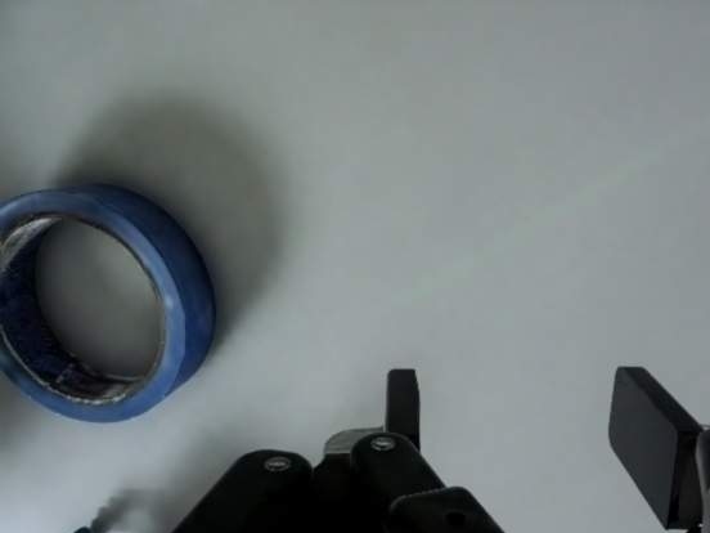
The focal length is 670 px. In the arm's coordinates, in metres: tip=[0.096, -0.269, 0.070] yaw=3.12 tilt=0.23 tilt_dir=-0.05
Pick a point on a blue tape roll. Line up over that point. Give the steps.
Blue tape roll: at (165, 273)
Spot straight below the gripper: (526, 304)
Offset right in the picture ≈ -0.132 m
Offset up in the picture ≈ 0.009 m
Picture right, in the arm's axes = (cos(yaw), sin(yaw)) = (cos(3.12), sin(3.12)) = (-1.000, 0.022)
Picture up, in the arm's axes = (-sin(yaw), cos(yaw)) = (-0.022, -1.000)
Move = offset right × picture right + offset up × picture up = -0.132 × (-1.000, 0.022) + 0.009 × (-0.022, -1.000) = (0.132, -0.012) m
New position = tip + move = (0.096, -0.269) + (0.132, -0.012) = (0.228, -0.281) m
Distance to move = √(0.132² + (-0.012)²) = 0.133 m
Lined up to begin with (within 0.02 m)? 0.133 ≥ 0.02, so no
